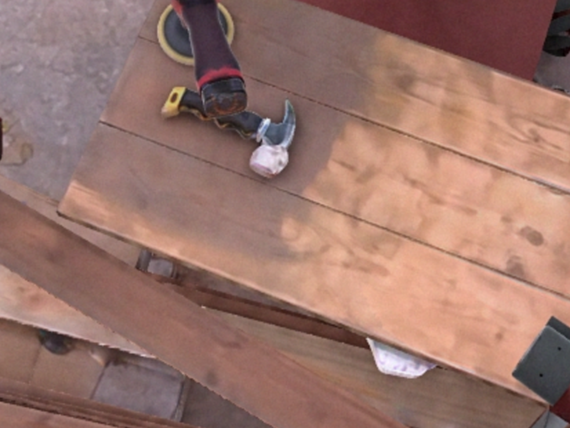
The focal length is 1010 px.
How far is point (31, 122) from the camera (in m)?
2.046
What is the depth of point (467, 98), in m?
1.271
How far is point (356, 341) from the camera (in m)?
1.340
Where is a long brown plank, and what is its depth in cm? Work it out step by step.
Position in the image: (287, 385)
Endpoints: (214, 391), (247, 334)
Size in pixels = √((247 − 214)² + (391 − 334)²) = 66 px
Actual size ≈ 7.6 cm
Depth = focal length × actual size / size in pixels = 1010 × 7.6 / 66 = 116.3 cm
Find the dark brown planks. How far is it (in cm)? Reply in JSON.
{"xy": [312, 330], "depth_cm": 134.5}
